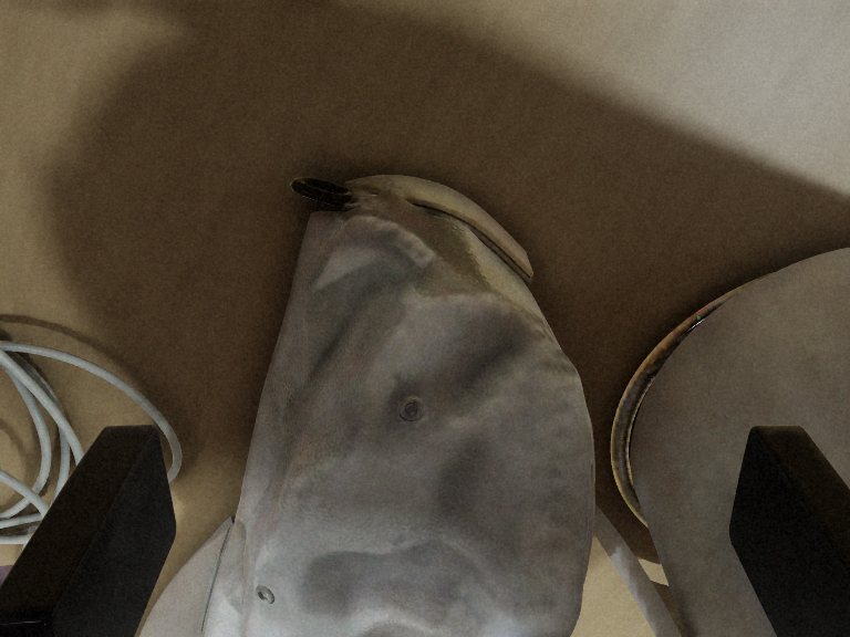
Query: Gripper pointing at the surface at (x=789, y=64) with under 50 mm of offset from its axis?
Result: no
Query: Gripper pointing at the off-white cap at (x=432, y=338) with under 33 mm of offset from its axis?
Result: yes
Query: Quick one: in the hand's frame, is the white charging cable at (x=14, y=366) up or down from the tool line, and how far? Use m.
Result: down 0.043 m
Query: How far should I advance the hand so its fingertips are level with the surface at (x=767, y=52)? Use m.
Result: about 0.111 m
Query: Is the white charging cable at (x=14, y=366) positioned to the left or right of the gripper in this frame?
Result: left
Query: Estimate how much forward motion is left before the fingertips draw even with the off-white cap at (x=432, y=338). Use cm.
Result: about 6.0 cm
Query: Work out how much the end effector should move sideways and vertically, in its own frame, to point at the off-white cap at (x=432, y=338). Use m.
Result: left 0.002 m, then down 0.014 m
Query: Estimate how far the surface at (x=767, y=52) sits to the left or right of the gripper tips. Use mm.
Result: right 88 mm
